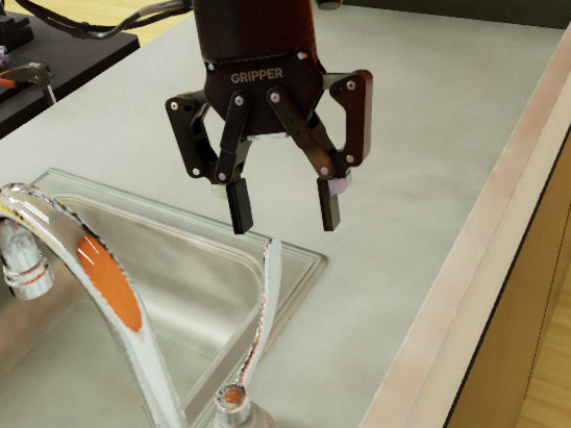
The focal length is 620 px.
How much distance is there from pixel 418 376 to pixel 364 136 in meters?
0.148

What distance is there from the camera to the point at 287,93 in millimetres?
395

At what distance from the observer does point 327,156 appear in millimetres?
402

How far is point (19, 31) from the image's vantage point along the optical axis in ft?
3.253

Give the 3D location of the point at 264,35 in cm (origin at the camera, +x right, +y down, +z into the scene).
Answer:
(-1.3, -10.6, 36.6)

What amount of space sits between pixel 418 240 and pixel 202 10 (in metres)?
0.290

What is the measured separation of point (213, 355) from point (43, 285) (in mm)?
332

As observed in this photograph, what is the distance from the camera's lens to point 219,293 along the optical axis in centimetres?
62.1

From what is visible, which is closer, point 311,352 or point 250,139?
point 250,139

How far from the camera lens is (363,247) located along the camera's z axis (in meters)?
0.559

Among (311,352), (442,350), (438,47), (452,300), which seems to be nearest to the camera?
(442,350)

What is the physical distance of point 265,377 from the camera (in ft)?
1.521

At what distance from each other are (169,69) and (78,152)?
213 millimetres

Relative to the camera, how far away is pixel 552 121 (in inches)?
20.70

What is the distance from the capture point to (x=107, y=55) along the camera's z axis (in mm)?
943

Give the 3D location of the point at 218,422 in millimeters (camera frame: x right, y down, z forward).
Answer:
(-42, 131, 393)

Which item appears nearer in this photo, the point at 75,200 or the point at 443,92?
the point at 75,200

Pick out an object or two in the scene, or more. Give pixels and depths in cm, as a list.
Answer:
- faucet handle (228,409): 37.1 cm
- faucet spout (103,274): 24.3 cm
